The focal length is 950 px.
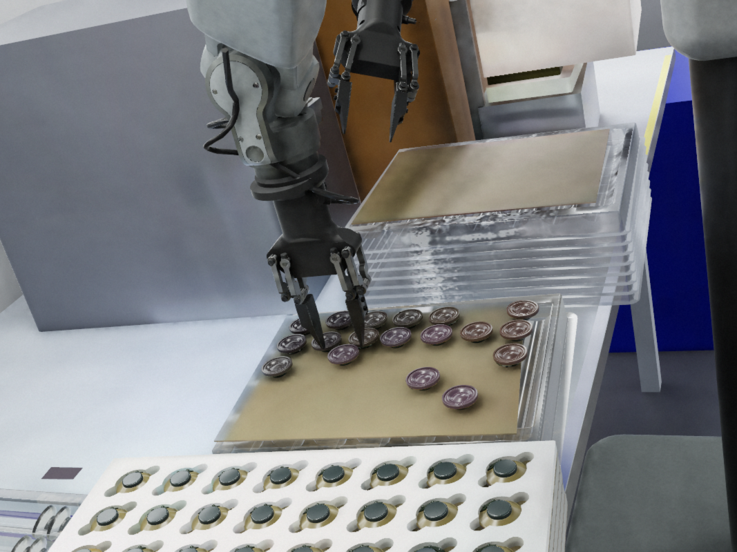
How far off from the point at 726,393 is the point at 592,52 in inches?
19.08

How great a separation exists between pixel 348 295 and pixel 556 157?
36.2cm

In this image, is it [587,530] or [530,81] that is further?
[587,530]

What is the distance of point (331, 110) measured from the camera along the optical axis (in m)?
1.327

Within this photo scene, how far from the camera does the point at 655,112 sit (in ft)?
4.916

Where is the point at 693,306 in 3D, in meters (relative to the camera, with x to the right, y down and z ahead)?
(0.731, 0.068, 2.147)

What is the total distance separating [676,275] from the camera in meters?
2.124

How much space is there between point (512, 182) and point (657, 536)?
23.95 inches

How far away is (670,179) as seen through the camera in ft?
6.634

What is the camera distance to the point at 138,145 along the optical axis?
3.745 feet

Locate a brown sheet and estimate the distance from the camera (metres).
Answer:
(494, 190), 1.095 metres

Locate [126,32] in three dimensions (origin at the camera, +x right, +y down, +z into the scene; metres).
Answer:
(-0.276, -0.278, 1.084)

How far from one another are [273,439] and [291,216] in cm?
21.0

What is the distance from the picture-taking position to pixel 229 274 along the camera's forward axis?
118.1cm

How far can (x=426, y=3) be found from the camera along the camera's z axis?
1.255 m

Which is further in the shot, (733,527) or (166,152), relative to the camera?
(733,527)

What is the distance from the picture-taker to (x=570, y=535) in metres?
1.421

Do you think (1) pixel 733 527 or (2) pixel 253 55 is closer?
(2) pixel 253 55
